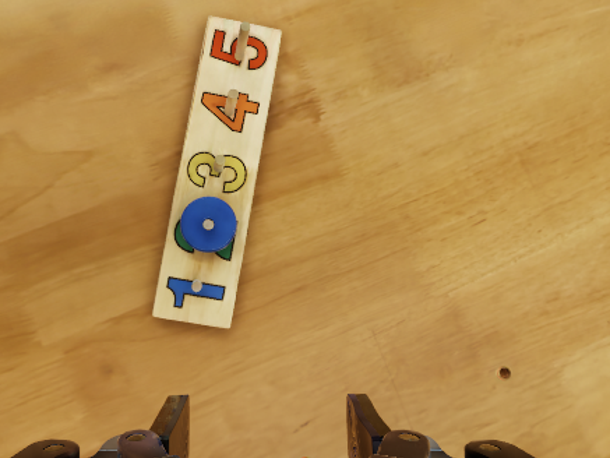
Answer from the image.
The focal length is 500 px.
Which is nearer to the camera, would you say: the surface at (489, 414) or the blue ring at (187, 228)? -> blue ring at (187, 228)
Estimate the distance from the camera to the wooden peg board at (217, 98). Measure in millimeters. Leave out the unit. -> 342
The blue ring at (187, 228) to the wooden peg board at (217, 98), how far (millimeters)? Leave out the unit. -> 94
